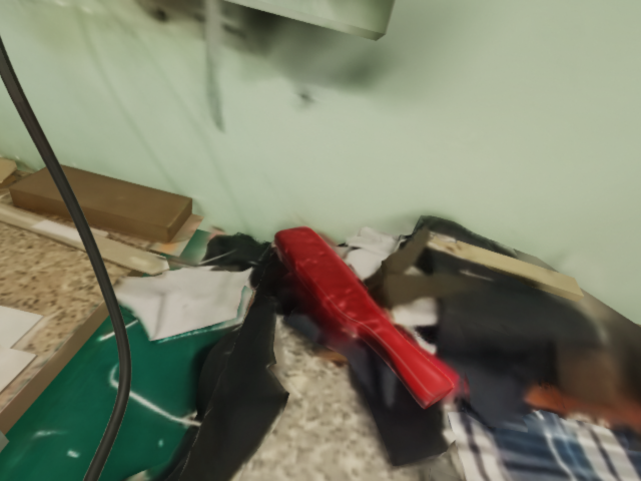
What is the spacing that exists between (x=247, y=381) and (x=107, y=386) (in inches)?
5.03

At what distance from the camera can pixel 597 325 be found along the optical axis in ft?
1.26

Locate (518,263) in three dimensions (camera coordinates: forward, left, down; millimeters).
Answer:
(400, -247, 29)

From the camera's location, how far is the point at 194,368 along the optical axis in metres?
0.32

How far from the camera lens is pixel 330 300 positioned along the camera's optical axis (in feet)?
1.15

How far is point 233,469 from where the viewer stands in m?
0.24

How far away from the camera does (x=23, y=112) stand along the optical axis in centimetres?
21.8

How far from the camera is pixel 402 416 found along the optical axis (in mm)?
294

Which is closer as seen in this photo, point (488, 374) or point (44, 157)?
point (44, 157)

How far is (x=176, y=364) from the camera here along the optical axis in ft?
1.05

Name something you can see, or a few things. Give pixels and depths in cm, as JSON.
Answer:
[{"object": "white cloth scrap", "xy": [207, 293], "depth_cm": 38.8}, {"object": "black fabric scraps", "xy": [227, 411], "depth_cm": 26.8}, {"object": "white sheet", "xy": [8, 323], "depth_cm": 29.3}, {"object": "black offcuts", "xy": [238, 260], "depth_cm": 44.7}]

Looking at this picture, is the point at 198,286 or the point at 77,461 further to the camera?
the point at 198,286

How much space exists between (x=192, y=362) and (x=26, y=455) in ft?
0.42

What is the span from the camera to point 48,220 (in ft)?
1.31

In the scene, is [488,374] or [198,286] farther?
[198,286]

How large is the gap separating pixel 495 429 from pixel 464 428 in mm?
33

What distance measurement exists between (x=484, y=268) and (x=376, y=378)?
19.1 cm

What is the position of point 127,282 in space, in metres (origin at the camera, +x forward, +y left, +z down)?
(0.360, 0.214, 0.047)
